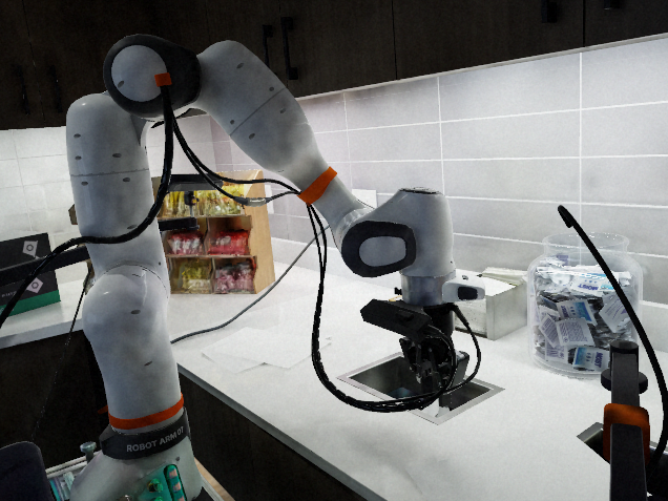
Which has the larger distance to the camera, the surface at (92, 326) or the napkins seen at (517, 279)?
napkins seen at (517, 279)
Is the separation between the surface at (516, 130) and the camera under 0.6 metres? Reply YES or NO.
NO
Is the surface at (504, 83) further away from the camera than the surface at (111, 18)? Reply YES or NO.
NO
